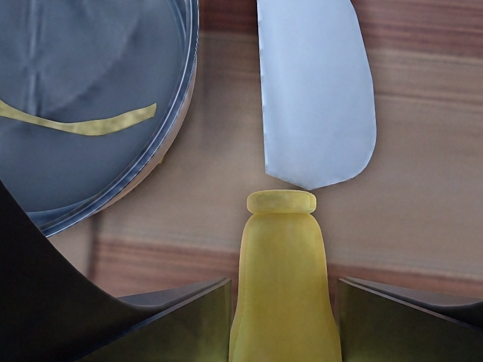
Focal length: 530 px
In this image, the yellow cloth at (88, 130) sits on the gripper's left.
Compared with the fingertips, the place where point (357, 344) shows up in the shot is lower.
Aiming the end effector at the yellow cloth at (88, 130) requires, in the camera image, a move up.
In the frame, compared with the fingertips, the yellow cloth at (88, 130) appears higher.
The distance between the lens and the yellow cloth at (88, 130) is 14.1 cm.
